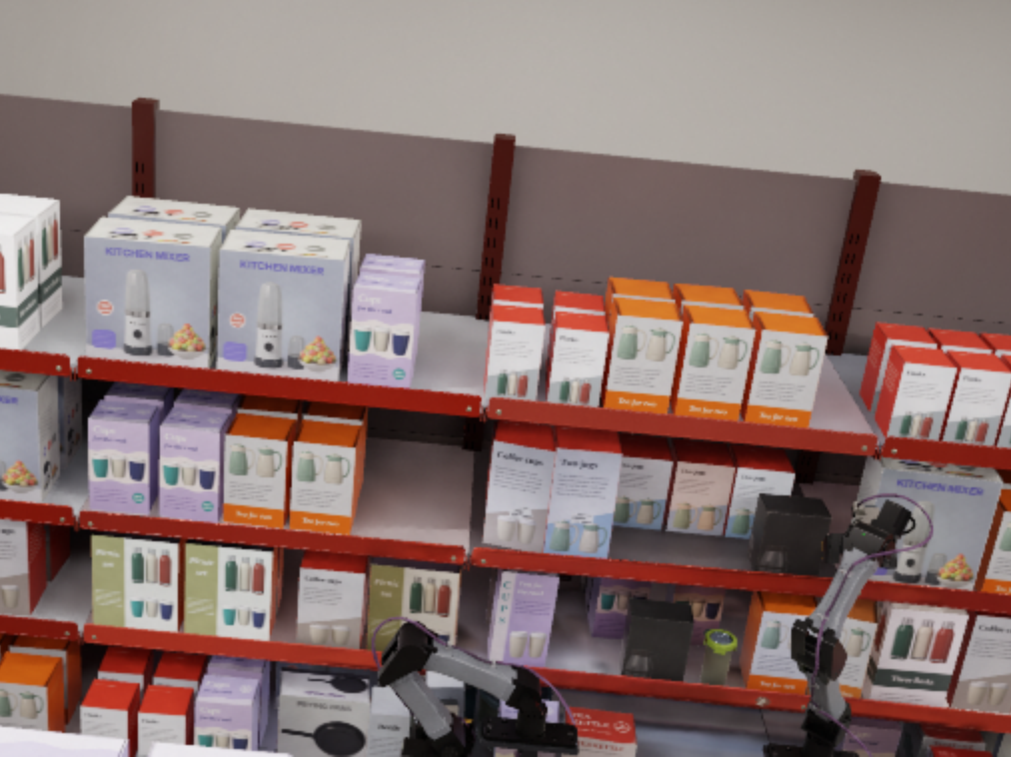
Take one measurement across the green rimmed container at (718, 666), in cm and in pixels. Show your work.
Real size ≈ 12.9 cm
Edge pixels: (715, 684), (722, 629)
Size in pixels = √((722 − 715)² + (684 − 629)²) = 55 px
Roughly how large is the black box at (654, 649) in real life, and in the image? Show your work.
Real size ≈ 18.4 cm
Edge pixels: (652, 678), (660, 601)
Size in pixels = √((660 − 652)² + (678 − 601)²) = 77 px
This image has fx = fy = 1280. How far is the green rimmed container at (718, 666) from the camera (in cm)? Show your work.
Distance from the camera = focal length × real size / size in pixels = 1280 × 12.9 / 55 = 300.2 cm
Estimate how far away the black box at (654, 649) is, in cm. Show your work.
Distance from the camera = focal length × real size / size in pixels = 1280 × 18.4 / 77 = 305.9 cm
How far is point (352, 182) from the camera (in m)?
3.104
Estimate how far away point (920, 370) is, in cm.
270.2
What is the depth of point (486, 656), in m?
3.050
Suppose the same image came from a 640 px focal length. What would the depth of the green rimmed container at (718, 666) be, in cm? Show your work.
Distance from the camera = focal length × real size / size in pixels = 640 × 12.9 / 55 = 150.1 cm
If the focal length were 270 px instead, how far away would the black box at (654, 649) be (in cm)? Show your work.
Distance from the camera = focal length × real size / size in pixels = 270 × 18.4 / 77 = 64.5 cm
